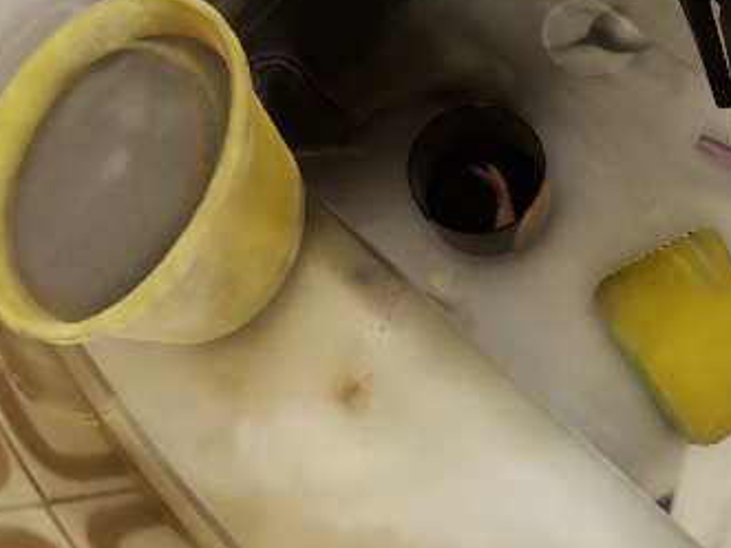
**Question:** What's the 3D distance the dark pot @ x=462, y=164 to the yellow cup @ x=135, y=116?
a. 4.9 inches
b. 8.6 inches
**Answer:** b

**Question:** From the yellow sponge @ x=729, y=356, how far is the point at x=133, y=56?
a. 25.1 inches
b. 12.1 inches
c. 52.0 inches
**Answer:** b

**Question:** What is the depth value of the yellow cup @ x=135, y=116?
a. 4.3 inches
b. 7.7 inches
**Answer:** b

